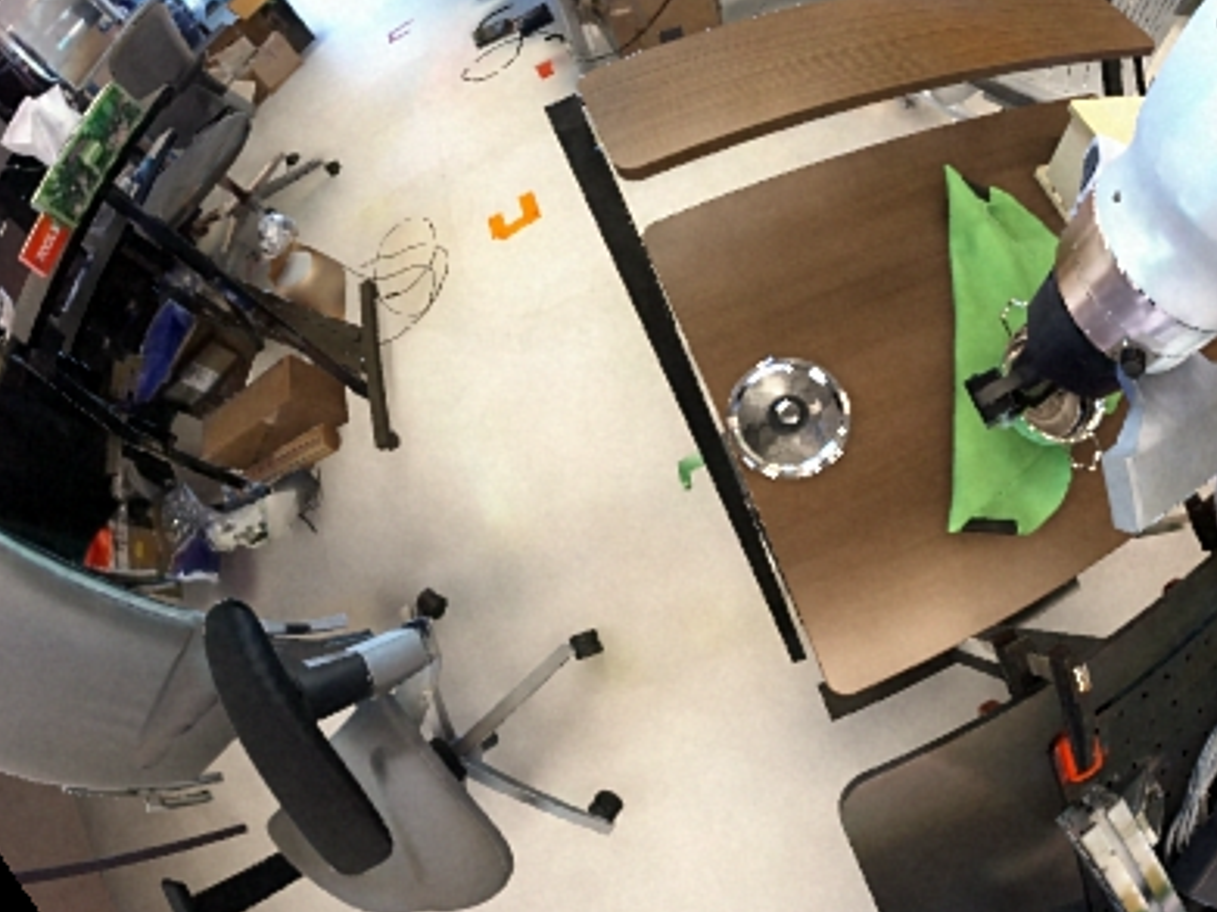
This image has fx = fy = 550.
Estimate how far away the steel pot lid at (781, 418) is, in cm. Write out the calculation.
True size ≈ 9.8 cm
Edges: (725, 418), (848, 418)
Apparent size = 848 - 725 = 123 px
Distance = focal length · true size / apparent size = 550 · 9.8 / 123 = 43.8 cm
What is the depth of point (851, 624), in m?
0.378
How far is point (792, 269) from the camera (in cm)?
46.6
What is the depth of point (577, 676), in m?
1.074
